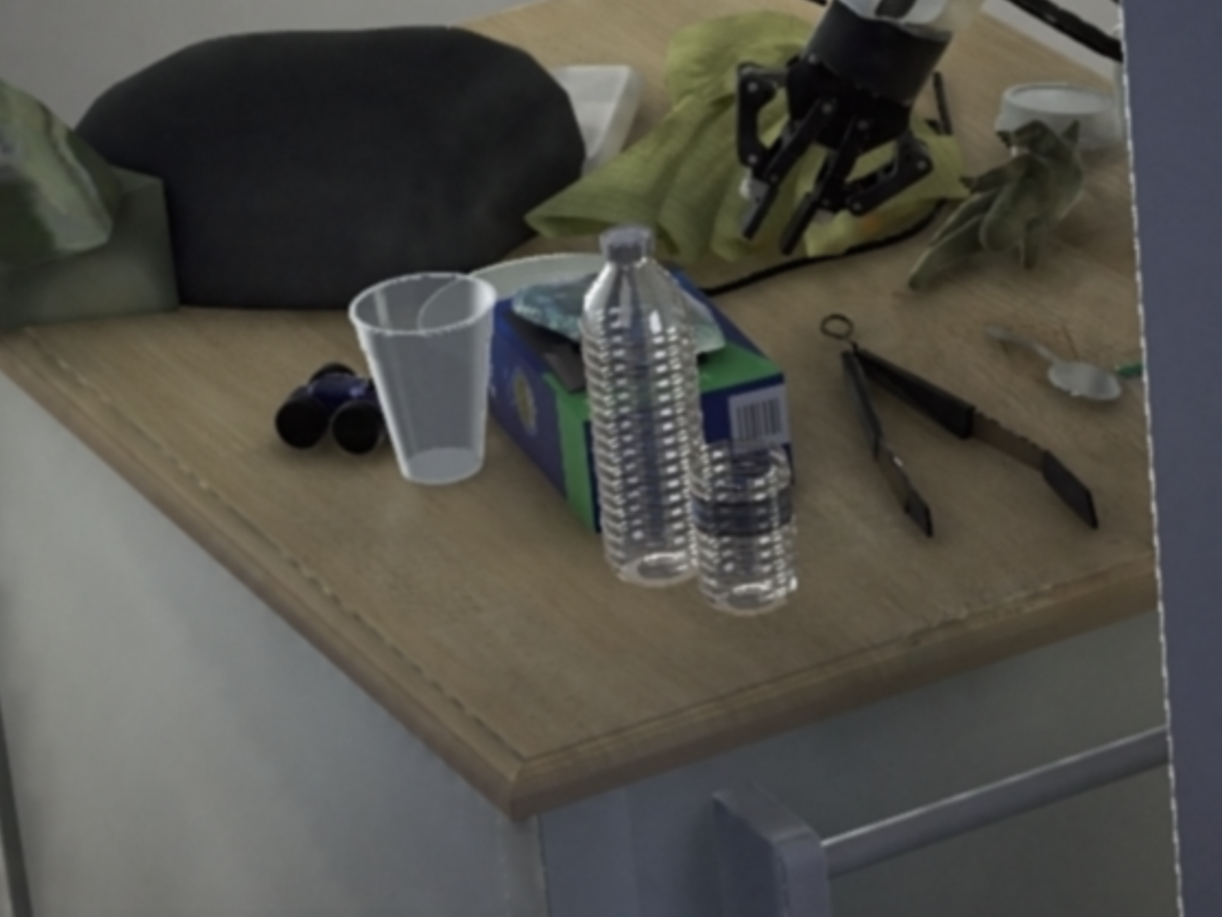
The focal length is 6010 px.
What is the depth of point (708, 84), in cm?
399.1
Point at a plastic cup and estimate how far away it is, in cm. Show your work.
Position in the image: (428, 378)
Edges: (423, 273), (423, 484)
Span in pixels = 484 − 273 = 211 px
True span ≈ 12.8 cm
Distance from the camera = focal length × true span ÷ span in pixels = 6010 × 12.8 ÷ 211 = 364.6 cm
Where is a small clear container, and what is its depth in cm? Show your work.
Position in the image: (756, 496)
Edges: (735, 439), (752, 615)
Span in pixels = √((752 − 735)² + (615 − 439)²) = 177 px
True span ≈ 10.1 cm
Distance from the camera = focal length × true span ÷ span in pixels = 6010 × 10.1 ÷ 177 = 342.9 cm
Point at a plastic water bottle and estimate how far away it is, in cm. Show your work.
Position in the image: (636, 385)
Edges: (629, 262), (664, 586)
Span in pixels = √((664 − 629)² + (586 − 262)²) = 326 px
True span ≈ 19.5 cm
Distance from the camera = focal length × true span ÷ span in pixels = 6010 × 19.5 ÷ 326 = 359.5 cm
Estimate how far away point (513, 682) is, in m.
3.359
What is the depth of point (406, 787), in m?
3.522
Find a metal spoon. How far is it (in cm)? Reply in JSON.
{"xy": [1092, 383], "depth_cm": 362.4}
